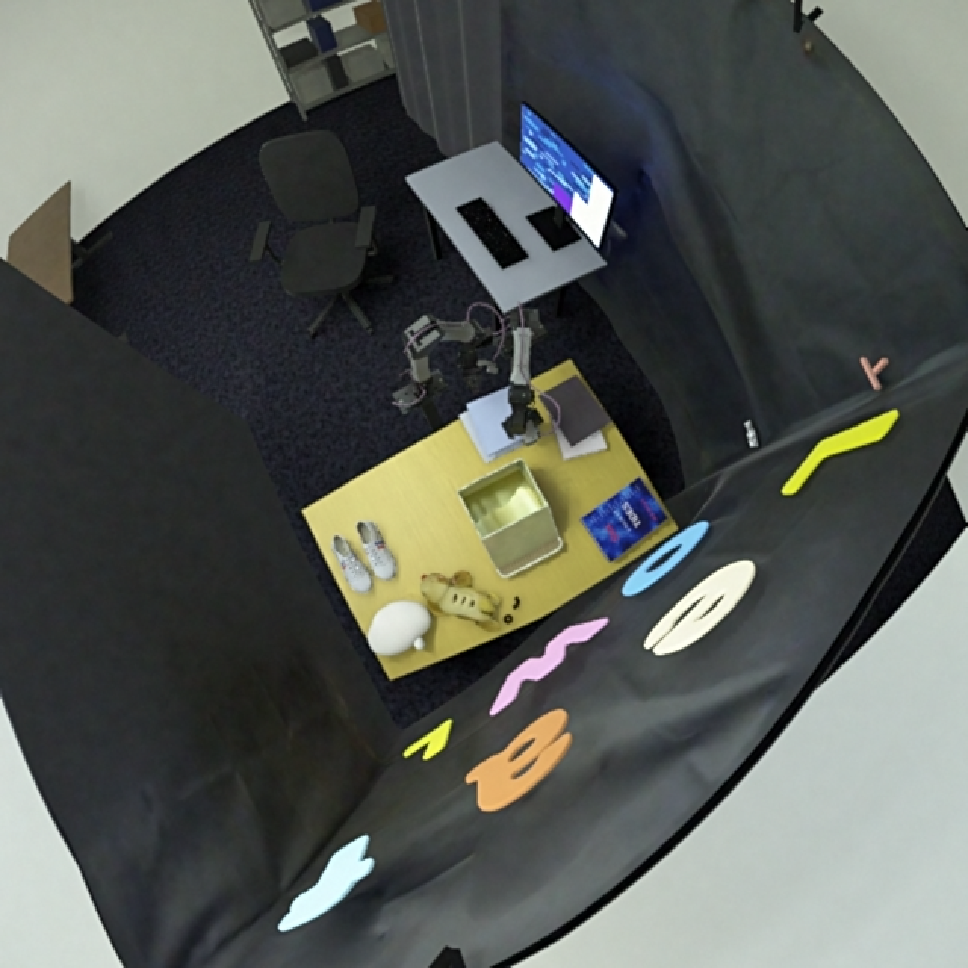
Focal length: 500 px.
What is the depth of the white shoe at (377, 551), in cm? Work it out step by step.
Actual size ≈ 24.3 cm
Endpoints: (362, 522), (391, 578)
Size in the image = √((391 − 362)² + (578 − 522)²) = 63 px
Distance = focal length × actual size ÷ size in the image = 500 × 24.3 ÷ 63 = 192.9 cm
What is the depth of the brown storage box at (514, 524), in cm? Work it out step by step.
Actual size ≈ 36.6 cm
Endpoints: (489, 473), (534, 563)
Size in the image = √((534 − 489)² + (563 − 473)²) = 101 px
Distance = focal length × actual size ÷ size in the image = 500 × 36.6 ÷ 101 = 181.2 cm
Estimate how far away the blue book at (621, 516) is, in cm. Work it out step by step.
Actual size ≈ 19.2 cm
Endpoints: (609, 499), (639, 541)
Size in the image = √((639 − 609)² + (541 − 499)²) = 52 px
Distance = focal length × actual size ÷ size in the image = 500 × 19.2 ÷ 52 = 184.6 cm
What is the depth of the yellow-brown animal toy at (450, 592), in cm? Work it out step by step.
Actual size ≈ 27.6 cm
Endpoints: (420, 583), (494, 607)
Size in the image = √((494 − 420)² + (607 − 583)²) = 78 px
Distance = focal length × actual size ÷ size in the image = 500 × 27.6 ÷ 78 = 176.9 cm
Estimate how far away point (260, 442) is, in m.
2.71
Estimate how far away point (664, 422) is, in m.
2.63
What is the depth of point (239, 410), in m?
2.75
